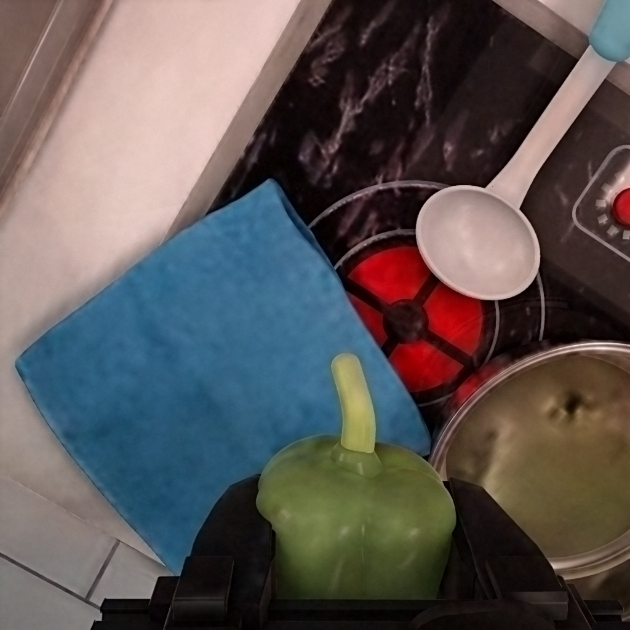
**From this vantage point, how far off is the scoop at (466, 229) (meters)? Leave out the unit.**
0.227

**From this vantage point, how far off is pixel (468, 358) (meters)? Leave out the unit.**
0.240

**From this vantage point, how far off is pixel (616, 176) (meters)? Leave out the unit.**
0.224

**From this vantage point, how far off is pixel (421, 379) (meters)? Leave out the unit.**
0.243

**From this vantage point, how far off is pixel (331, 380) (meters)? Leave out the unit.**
0.237

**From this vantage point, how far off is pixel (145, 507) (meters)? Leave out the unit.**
0.254

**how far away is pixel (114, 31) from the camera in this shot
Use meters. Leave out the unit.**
0.222

